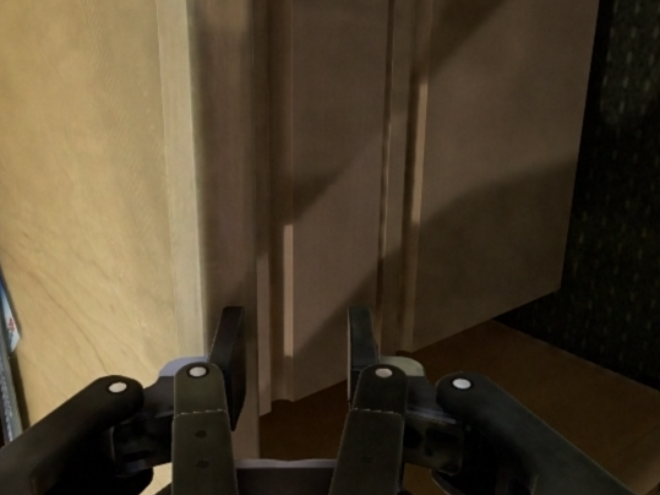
From the viewpoint of this photo, the spot at (116, 358) is 0.285 m away.
Relative to the camera, the spot at (596, 219) sits at a depth of 0.854 m.
The photo places the spot at (658, 270) at a depth of 0.808 m.
Relative to the camera, the spot at (467, 446) sits at a depth of 0.164 m.
Measured from the camera, the spot at (525, 289) is 0.773 m away.
